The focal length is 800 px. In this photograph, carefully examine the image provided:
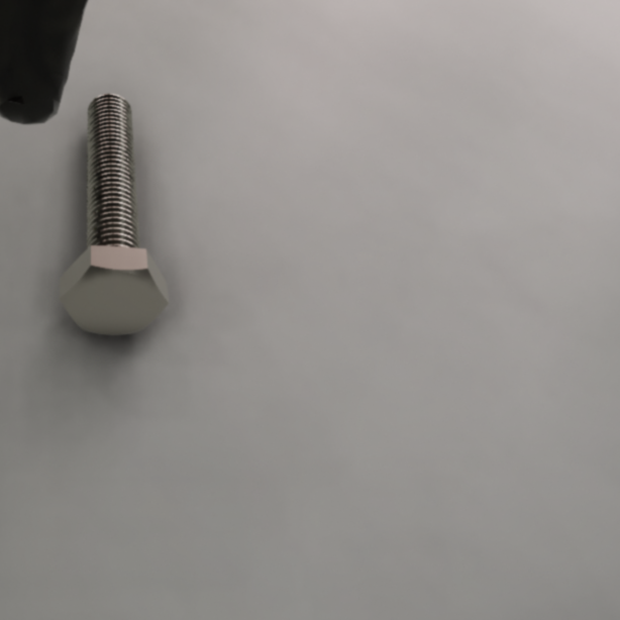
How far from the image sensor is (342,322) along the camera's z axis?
162mm

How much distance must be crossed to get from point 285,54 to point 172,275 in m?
0.10

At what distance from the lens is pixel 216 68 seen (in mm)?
211

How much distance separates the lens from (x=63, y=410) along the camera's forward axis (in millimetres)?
132

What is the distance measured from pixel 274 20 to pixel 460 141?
6.7 centimetres

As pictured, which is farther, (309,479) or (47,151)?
(47,151)

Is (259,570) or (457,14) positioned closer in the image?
(259,570)

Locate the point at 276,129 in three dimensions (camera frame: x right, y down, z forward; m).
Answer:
(-0.008, -0.045, 0.199)

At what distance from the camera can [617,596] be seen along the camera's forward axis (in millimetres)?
137

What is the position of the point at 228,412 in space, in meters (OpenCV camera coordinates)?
(-0.014, 0.018, 0.141)

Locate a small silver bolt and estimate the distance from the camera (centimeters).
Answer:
(102, 274), 13.3 centimeters

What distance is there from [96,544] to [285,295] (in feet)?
0.21

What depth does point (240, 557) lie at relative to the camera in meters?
0.12

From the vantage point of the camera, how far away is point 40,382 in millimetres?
135

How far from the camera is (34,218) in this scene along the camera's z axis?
0.16 metres

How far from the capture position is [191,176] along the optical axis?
0.588 feet

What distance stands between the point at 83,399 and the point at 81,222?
43 millimetres

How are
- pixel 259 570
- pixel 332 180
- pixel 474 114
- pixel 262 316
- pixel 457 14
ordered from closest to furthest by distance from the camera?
1. pixel 259 570
2. pixel 262 316
3. pixel 332 180
4. pixel 474 114
5. pixel 457 14
